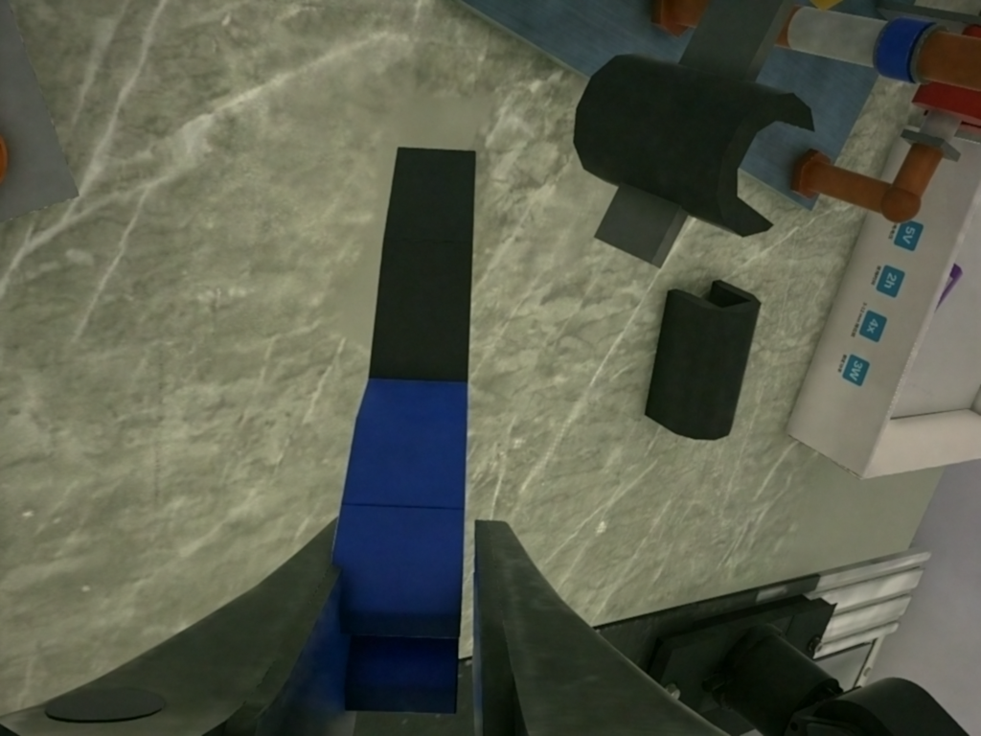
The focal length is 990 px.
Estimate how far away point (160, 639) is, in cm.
41.9
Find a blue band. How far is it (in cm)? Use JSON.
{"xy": [890, 41], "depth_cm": 34.3}
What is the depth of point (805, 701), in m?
0.67
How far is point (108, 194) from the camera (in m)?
0.33
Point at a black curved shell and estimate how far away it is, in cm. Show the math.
Location: (715, 368)
Endpoints: (682, 435), (718, 280)
Size in the image = √((718 − 682)² + (435 − 280)²) = 159 px
Actual size ≈ 8.8 cm
Depth = focal length × actual size ÷ size in the image = 990 × 8.8 ÷ 159 = 54.8 cm
